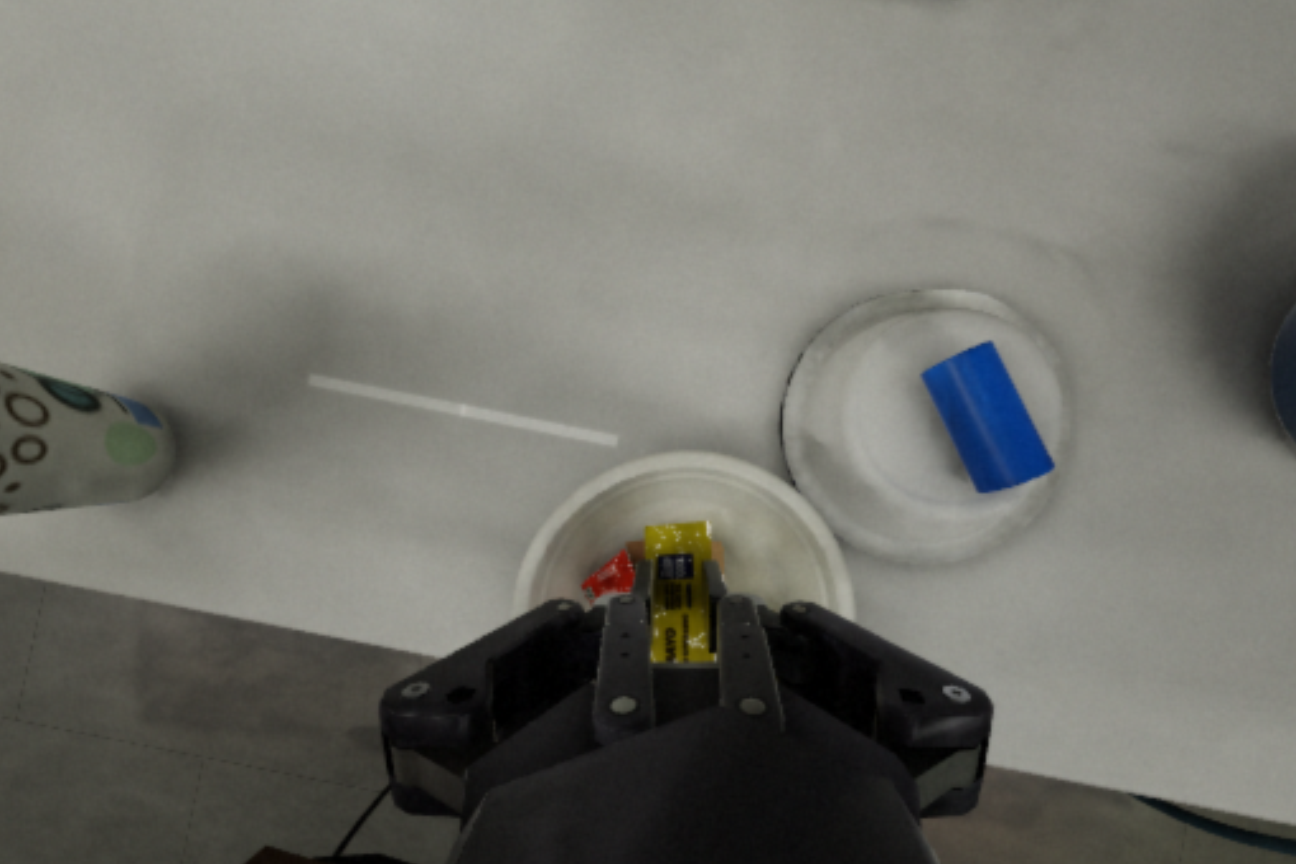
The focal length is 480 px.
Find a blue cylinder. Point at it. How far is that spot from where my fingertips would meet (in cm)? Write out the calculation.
Where the fingertips would meet: pixel (679, 583), depth ≈ 19.6 cm
Blue cylinder: pixel (997, 440), depth ≈ 19.7 cm
Forward = object depth − fingertip depth = 19.7 − 19.6 = 0.1 cm
Right of the fingertips ≈ 13.2 cm
Down from the fingertips ≈ -5.8 cm
Distance = √(forward² + right² + down²) = √(0.1² + 13.2² + (-5.8)²) = 14.4 cm
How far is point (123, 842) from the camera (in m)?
1.119
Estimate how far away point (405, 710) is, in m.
0.098
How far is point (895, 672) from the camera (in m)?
0.111
